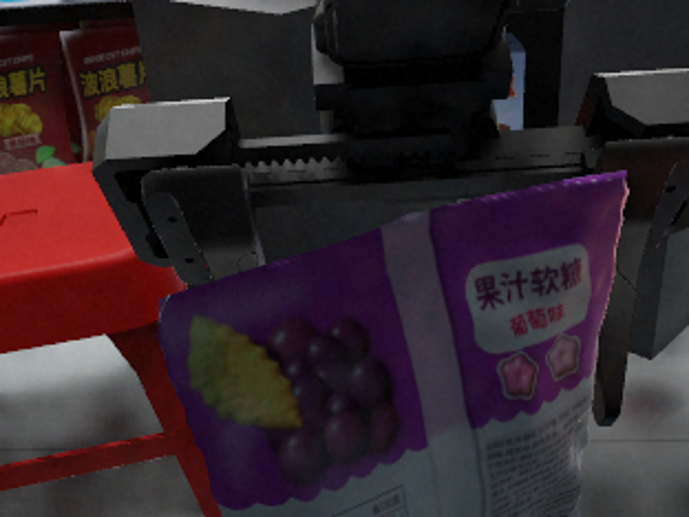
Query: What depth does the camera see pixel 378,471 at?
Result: I'd say 15.8 centimetres.
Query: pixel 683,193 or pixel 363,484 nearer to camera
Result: Pixel 363,484, I think.
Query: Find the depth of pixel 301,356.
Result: Roughly 15.0 centimetres.
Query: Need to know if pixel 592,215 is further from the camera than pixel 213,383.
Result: Yes.
